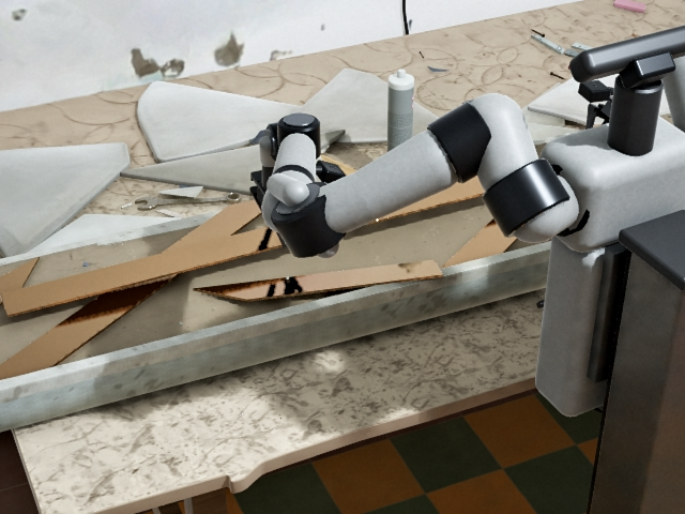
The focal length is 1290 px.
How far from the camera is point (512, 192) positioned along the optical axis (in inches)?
62.12

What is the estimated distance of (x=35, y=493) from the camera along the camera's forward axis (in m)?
1.774

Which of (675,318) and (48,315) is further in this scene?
(48,315)

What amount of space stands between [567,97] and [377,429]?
1038 millimetres

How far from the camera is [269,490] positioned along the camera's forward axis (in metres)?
2.954

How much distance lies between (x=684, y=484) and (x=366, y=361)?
1.687ft

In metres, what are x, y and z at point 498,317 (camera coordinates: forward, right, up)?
(2.098, 0.255, -0.099)

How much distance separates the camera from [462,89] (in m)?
2.757

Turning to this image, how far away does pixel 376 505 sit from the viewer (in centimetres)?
291.4

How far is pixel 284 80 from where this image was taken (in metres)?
2.788

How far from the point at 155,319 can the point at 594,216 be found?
0.719 meters

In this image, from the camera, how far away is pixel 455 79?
9.166 ft

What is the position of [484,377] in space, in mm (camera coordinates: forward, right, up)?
(1974, 218, -185)

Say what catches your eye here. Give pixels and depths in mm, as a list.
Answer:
- silver wrench (154, 202): 2368 mm
- long brown strip (101, 277): 2023 mm
- pointed brown strip (382, 274): 2043 mm

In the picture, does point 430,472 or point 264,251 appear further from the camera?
point 430,472

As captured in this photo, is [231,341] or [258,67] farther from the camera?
[258,67]

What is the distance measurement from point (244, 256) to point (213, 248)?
53 millimetres

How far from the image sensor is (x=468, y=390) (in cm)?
195.0
